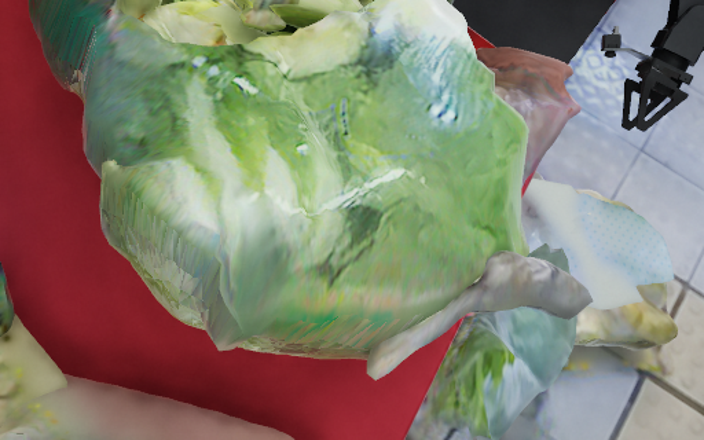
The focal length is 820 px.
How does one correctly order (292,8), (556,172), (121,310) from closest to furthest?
(292,8), (121,310), (556,172)

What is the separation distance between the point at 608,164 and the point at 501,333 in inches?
30.13

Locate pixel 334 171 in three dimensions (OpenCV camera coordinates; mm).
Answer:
(-13, -37, 615)

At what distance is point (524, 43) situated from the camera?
143.4 cm

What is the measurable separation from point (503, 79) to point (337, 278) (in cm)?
42.9

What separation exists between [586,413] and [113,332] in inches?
37.02

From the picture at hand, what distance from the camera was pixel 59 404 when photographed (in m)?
0.735

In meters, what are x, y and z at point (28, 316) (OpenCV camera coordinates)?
(-0.339, 0.102, 0.860)

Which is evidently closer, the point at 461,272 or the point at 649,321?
the point at 461,272

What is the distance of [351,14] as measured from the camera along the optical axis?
671 mm

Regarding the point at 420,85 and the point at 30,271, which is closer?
the point at 420,85

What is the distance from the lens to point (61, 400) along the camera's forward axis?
0.739 meters

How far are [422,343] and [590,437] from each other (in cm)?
94.3

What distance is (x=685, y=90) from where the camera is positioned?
1.750 meters

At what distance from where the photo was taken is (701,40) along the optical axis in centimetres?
120.0

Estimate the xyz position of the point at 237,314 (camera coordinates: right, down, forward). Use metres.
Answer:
(-0.084, 0.069, 0.599)

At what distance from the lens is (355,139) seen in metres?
0.630

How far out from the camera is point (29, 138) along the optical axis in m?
0.928

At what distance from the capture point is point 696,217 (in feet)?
5.405

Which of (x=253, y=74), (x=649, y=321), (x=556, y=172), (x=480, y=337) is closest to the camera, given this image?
(x=253, y=74)

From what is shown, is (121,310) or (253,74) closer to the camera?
(253,74)

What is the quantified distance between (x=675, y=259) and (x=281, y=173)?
1.235 m

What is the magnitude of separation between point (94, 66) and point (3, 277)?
10.10 inches
